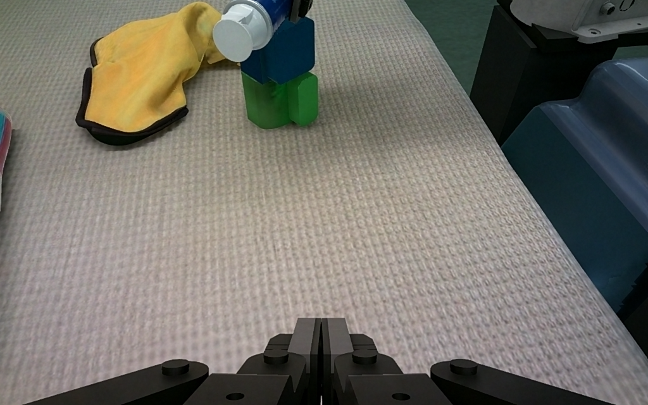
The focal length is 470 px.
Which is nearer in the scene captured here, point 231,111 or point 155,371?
point 155,371

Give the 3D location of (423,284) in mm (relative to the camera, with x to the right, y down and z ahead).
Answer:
(85, 70, 398)

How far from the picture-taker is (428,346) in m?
0.36

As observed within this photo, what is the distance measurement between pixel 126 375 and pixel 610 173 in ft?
2.04

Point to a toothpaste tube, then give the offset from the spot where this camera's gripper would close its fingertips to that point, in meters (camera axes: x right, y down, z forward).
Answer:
(240, 26), offset (-0.056, -0.163, 0.188)

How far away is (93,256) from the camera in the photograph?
42.0 centimetres

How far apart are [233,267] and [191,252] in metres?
0.04

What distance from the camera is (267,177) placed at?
491mm

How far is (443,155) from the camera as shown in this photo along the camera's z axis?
19.96 inches

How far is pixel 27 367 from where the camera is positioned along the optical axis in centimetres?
35.0

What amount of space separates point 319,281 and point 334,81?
1.015 ft

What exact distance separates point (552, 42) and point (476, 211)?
14.02 inches

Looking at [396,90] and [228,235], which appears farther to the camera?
[396,90]

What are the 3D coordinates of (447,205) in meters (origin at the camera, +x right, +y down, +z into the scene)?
(0.121, 0.003, 0.458)

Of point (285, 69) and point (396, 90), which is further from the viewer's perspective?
point (396, 90)

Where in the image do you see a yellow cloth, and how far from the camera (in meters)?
[114,103], 0.570 meters

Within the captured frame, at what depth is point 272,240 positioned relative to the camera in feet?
1.42

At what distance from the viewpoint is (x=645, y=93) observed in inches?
21.65

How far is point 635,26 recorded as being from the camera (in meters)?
0.67
